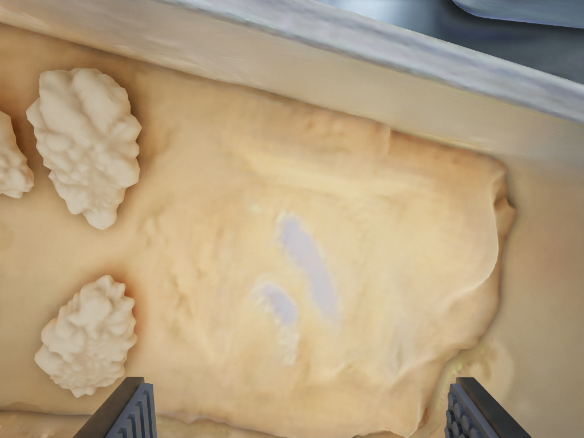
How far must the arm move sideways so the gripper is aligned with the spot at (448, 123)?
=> Around 0.083 m to the right.
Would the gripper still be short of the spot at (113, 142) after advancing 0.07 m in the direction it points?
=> yes
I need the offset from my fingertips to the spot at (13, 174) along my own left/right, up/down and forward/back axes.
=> Shift 0.162 m to the left, 0.060 m up and 0.106 m forward.
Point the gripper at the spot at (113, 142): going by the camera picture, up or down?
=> Up, in the camera frame.
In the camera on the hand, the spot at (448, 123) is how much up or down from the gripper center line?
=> Go 0.088 m up.
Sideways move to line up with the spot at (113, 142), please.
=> Best guess: 0.106 m to the left.
